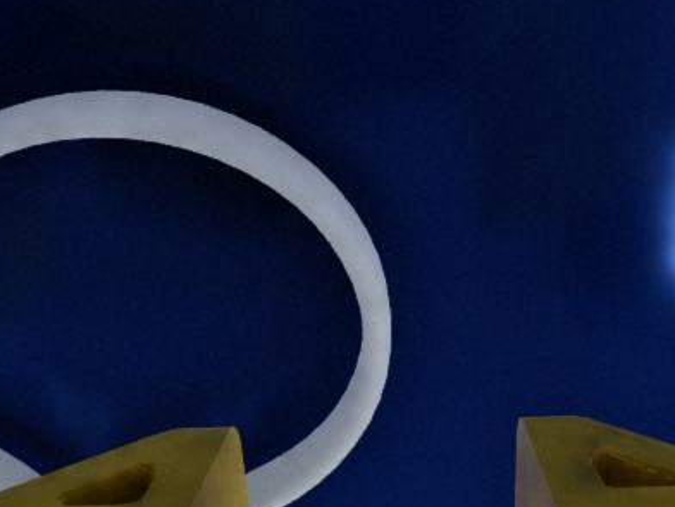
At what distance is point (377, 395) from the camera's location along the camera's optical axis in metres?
0.110

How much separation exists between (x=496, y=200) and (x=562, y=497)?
0.035 meters

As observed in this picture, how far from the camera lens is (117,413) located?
0.401ft

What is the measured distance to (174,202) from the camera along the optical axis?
107 millimetres

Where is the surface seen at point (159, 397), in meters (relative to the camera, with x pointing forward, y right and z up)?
(0.121, -0.017, -0.014)

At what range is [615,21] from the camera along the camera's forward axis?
0.096m

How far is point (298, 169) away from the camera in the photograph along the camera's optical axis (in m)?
0.100

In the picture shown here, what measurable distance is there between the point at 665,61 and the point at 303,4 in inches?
1.18

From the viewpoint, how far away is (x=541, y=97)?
0.329 feet

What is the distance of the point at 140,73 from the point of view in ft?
0.328

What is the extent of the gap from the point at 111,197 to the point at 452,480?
0.047 m

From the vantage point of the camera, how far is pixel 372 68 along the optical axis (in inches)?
3.90

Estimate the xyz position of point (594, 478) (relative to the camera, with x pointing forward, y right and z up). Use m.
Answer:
(0.080, 0.017, -0.015)

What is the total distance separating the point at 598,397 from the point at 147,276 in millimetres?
45

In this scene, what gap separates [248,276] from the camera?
4.41 inches

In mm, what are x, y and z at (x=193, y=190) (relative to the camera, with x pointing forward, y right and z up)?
(107, -12, 5)
